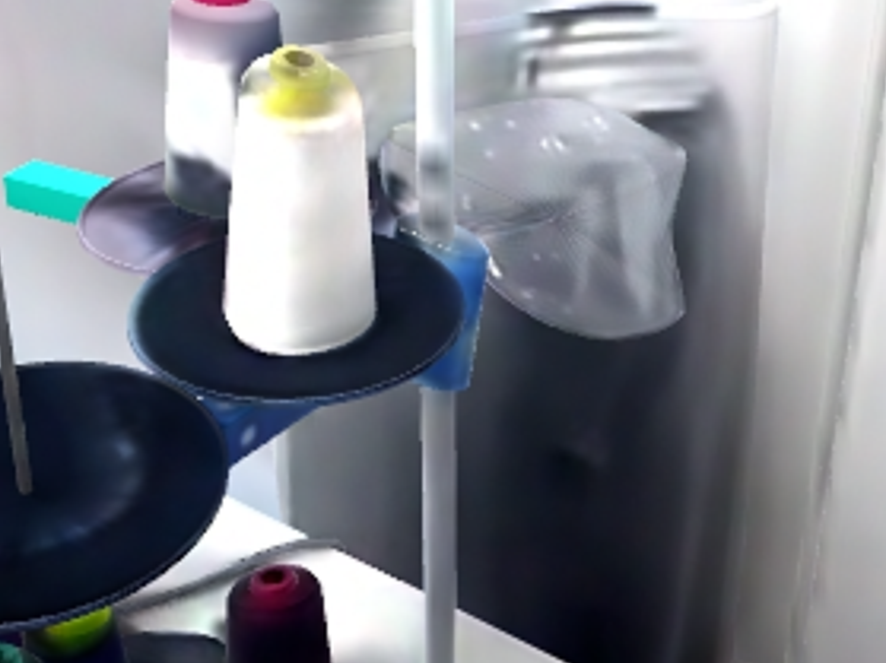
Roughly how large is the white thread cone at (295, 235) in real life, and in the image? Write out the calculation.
True span ≈ 12.7 cm
Endpoints: (282, 47), (303, 351)
Apparent span = sqrt((303 - 282)^2 + (351 - 47)^2) = 305 px
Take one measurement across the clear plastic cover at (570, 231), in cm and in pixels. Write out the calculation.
True span ≈ 14.6 cm
Endpoints: (570, 99), (570, 333)
Apparent span = 333 - 99 = 234 px
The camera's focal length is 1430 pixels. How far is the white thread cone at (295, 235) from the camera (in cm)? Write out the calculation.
Distance from the camera = focal length * true span / apparent span = 1430 * 12.7 / 305 = 59.5 cm
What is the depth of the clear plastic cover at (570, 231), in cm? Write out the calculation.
Distance from the camera = focal length * true span / apparent span = 1430 * 14.6 / 234 = 89.2 cm
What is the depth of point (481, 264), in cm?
70.7
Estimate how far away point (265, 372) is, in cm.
58.6
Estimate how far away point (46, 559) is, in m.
0.480
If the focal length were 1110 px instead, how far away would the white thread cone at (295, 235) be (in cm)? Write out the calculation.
Distance from the camera = focal length * true span / apparent span = 1110 * 12.7 / 305 = 46.2 cm
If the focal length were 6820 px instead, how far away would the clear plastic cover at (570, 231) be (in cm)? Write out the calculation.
Distance from the camera = focal length * true span / apparent span = 6820 * 14.6 / 234 = 425.5 cm
